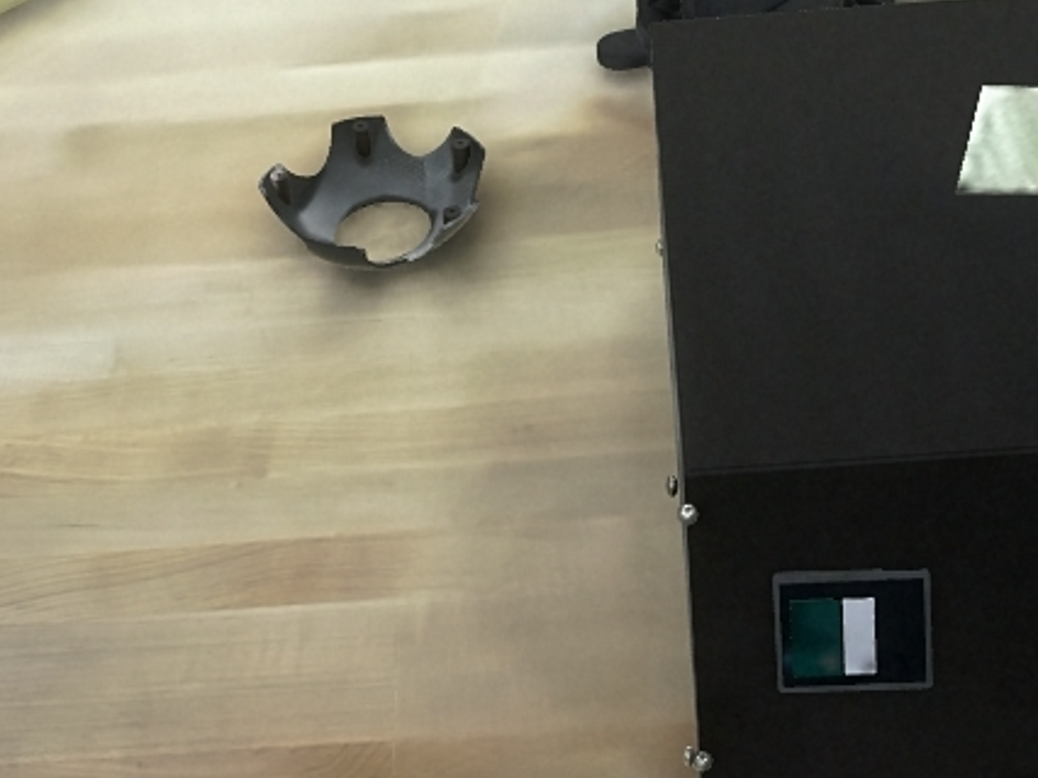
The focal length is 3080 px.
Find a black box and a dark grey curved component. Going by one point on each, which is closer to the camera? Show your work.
Black box: at (902, 447), depth ≈ 118.8 cm
Dark grey curved component: at (437, 179), depth ≈ 158.8 cm
Compare the depths: 118.8 < 158.8
Closer: black box
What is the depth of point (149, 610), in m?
1.370
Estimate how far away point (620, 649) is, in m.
1.324
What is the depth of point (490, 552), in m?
1.379
